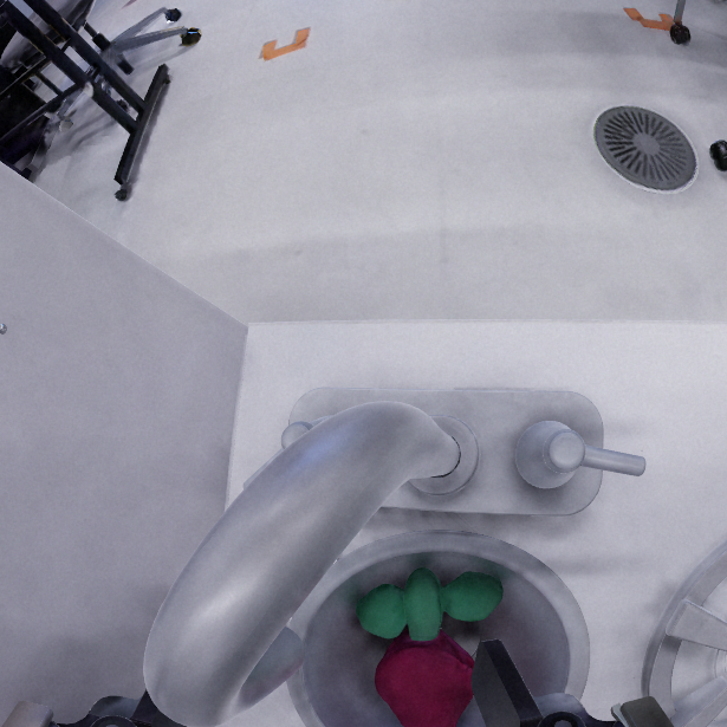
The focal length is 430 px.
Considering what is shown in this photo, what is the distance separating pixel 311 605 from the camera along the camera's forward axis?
204 mm

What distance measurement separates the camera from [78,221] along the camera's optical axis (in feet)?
0.431

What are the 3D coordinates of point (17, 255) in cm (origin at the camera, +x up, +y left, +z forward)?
(3.5, 11.5, 10.6)

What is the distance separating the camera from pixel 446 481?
0.597ft

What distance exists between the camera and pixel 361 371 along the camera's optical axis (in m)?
0.230

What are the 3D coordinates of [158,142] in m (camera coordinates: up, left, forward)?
(0.632, 0.578, 1.010)

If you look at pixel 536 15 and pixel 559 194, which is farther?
pixel 536 15

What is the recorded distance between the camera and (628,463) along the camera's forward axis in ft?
0.421

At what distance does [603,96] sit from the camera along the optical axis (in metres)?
0.687

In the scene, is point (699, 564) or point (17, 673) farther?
point (699, 564)

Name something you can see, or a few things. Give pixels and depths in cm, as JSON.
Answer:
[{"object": "pink beet toy", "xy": [439, 694], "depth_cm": 18.7}, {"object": "toy tap knob", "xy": [558, 453], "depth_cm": 13.3}, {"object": "grey tap faucet", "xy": [187, 656], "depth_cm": 5.1}]

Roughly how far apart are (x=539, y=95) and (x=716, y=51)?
62.0 centimetres

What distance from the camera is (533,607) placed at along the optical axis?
20.4 centimetres

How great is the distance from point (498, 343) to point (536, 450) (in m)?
0.076

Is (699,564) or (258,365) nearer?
(699,564)

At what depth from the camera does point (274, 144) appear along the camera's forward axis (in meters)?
0.871

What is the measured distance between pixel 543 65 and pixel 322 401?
96.5cm

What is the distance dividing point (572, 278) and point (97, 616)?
0.714 metres
